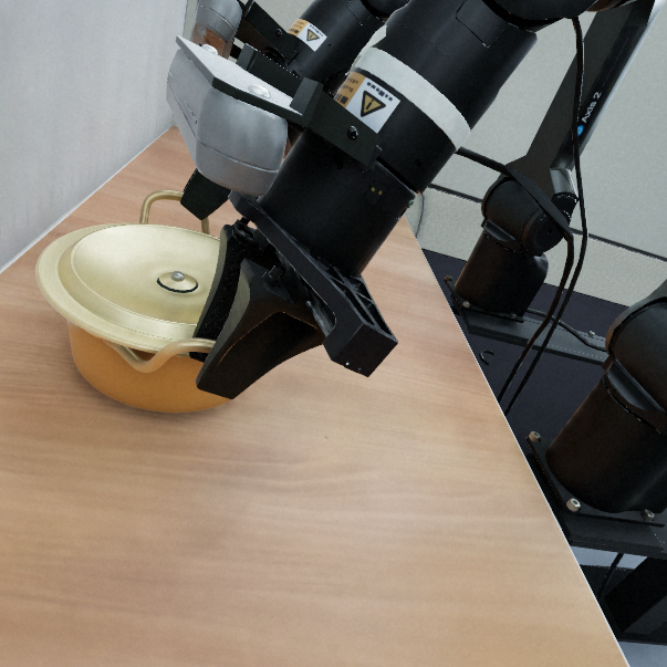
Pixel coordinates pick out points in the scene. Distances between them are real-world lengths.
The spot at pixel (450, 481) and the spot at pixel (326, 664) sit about 165 mm from each other.
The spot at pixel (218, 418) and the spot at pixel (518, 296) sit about 444 mm from each other.
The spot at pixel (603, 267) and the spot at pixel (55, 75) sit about 1134 mm from each other.
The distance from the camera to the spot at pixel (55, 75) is 430 mm.
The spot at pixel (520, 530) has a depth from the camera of 343 mm.
